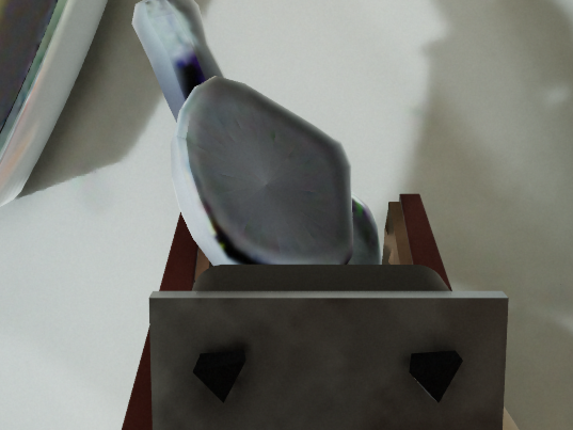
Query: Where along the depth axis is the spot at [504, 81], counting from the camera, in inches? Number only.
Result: 9.9
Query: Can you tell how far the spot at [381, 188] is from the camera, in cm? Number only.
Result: 25.5
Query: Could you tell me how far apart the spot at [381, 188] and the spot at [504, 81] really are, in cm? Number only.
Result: 4.5
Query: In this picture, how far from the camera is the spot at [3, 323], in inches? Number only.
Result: 10.1
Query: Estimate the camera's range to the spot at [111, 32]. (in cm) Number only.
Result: 24.7
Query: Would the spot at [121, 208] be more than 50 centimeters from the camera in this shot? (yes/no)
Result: No
